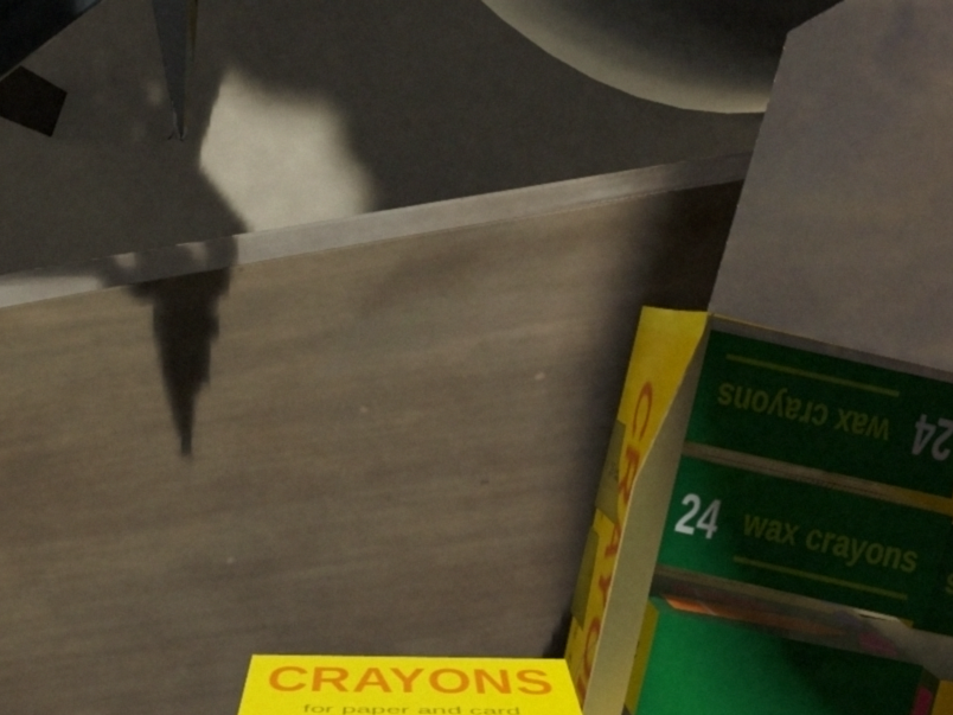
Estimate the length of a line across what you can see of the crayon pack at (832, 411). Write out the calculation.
Actual size ≈ 2.8 cm
Edges: (819, 471), (844, 359)
Size in the image = sqrt((844 - 819)^2 + (471 - 359)^2) = 115 px
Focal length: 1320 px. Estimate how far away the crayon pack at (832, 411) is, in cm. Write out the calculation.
Depth = focal length * actual size / size in the image = 1320 * 2.8 / 115 = 32.1 cm
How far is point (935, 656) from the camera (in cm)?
35.5
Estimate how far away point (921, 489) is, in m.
0.32
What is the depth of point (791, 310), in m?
0.32
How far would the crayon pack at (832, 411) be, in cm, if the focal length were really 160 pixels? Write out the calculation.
Depth = focal length * actual size / size in the image = 160 * 2.8 / 115 = 3.9 cm
